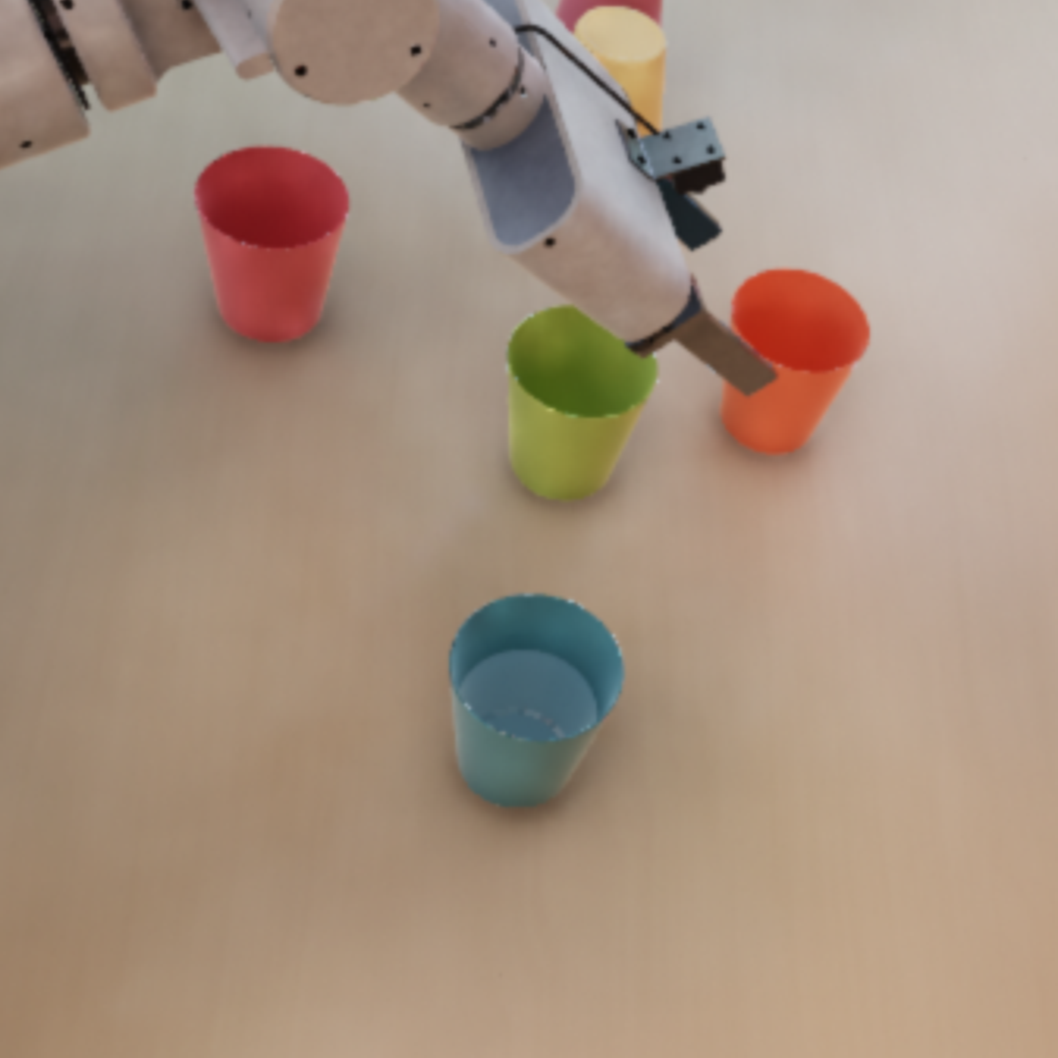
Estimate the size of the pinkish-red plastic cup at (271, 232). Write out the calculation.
Physical size ≈ 10.1 cm
Edge pixels: (271, 148), (271, 342)
Size in the image = 342 − 148 = 194 px
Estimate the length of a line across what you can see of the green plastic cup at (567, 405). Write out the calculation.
Physical size ≈ 6.8 cm
Edge pixels: (508, 376), (627, 436)
Size in the image = √((627 − 508)² + (436 − 376)²) = 133 px
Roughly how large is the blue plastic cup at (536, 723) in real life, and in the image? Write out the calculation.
Physical size ≈ 9.9 cm
Edge pixels: (536, 594), (536, 806)
Size in the image = 806 − 594 = 212 px
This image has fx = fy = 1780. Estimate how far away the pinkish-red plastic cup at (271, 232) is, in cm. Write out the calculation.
Distance = focal length × physical size ÷ size in the image = 1780 × 10.1 ÷ 194 = 92.7 cm
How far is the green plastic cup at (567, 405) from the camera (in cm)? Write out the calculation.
Distance = focal length × physical size ÷ size in the image = 1780 × 6.8 ÷ 133 = 91.0 cm
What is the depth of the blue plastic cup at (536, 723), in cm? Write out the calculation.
Distance = focal length × physical size ÷ size in the image = 1780 × 9.9 ÷ 212 = 83.1 cm
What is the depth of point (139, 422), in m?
0.902
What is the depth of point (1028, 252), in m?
1.148
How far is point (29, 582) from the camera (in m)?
0.832
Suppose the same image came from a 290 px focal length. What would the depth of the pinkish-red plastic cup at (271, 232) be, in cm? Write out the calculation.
Distance = focal length × physical size ÷ size in the image = 290 × 10.1 ÷ 194 = 15.1 cm
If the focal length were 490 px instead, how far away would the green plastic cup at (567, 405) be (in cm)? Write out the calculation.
Distance = focal length × physical size ÷ size in the image = 490 × 6.8 ÷ 133 = 25.1 cm
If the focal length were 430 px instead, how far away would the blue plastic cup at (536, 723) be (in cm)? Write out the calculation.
Distance = focal length × physical size ÷ size in the image = 430 × 9.9 ÷ 212 = 20.1 cm
